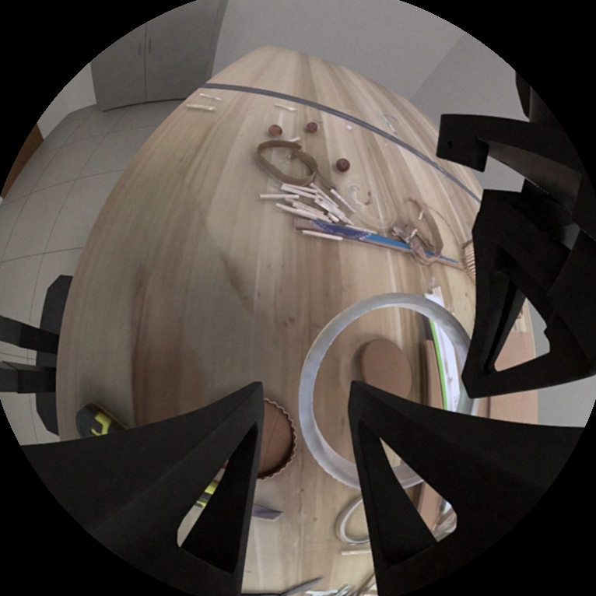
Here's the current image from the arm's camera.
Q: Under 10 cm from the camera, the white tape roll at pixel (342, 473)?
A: yes
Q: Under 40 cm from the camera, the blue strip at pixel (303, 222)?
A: yes
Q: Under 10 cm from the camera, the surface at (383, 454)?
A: yes
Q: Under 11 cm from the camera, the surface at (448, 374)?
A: no
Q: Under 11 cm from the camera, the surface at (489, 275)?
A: yes
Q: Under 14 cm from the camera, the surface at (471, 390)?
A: yes
